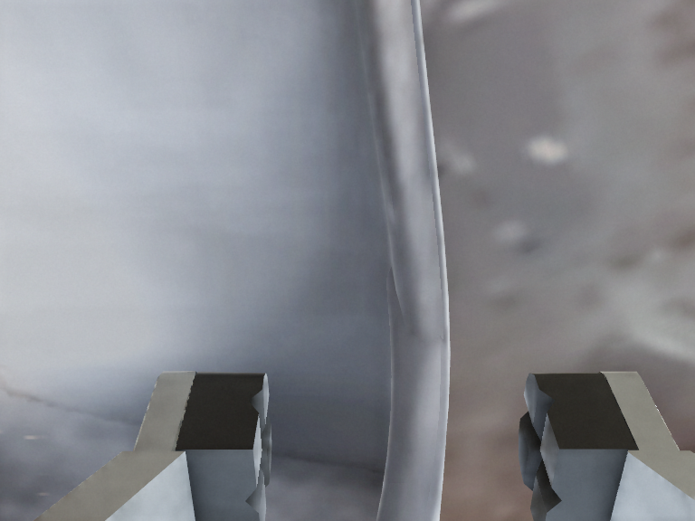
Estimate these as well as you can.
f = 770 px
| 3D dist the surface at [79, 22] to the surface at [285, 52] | 1 inch |
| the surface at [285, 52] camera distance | 4 inches |
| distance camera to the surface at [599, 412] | 4 inches |
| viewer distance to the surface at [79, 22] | 4 inches |
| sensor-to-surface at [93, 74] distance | 4 inches |
